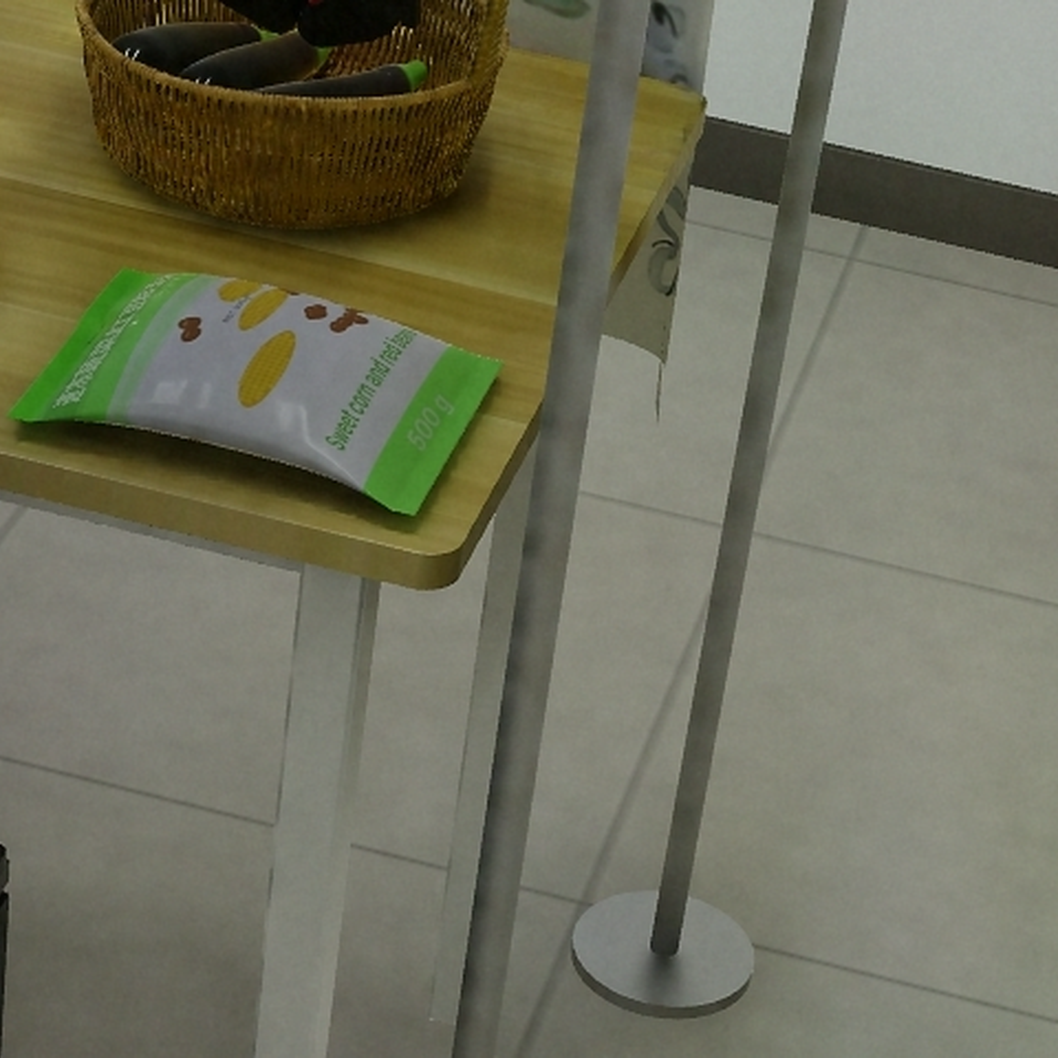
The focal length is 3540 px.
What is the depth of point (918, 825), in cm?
290.2
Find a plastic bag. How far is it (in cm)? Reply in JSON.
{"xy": [186, 378], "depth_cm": 179.2}
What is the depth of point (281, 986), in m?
1.962
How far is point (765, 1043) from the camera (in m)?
2.635
